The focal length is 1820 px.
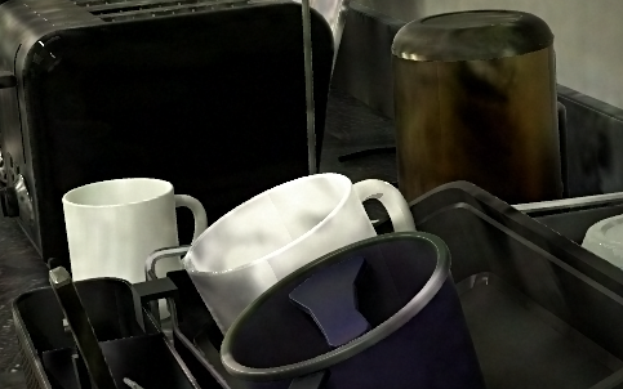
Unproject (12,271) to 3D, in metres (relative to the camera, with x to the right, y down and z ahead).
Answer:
(-0.235, 0.060, 1.430)

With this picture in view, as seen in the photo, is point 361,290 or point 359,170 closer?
point 361,290

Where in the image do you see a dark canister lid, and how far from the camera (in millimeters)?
(437, 44), 1086 millimeters

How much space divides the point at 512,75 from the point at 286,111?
364 mm

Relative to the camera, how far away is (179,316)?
78.2cm

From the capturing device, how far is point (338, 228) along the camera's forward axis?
0.73 m

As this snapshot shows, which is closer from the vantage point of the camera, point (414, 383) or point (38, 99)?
point (414, 383)

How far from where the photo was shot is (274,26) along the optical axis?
1.40 m

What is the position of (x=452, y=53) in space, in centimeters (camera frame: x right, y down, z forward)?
(8.3, -8.4, 108.1)

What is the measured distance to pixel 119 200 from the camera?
1.31 meters

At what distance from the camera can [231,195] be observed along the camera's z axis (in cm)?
142.2

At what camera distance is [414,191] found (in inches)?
44.10

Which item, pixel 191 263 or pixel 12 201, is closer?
pixel 191 263

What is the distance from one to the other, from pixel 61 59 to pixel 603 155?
41.1cm

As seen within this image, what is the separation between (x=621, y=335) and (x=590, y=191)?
2.341 feet

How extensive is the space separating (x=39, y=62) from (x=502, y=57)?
424mm

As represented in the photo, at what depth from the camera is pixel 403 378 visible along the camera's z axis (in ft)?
2.12

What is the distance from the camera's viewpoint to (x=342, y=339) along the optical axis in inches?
25.69
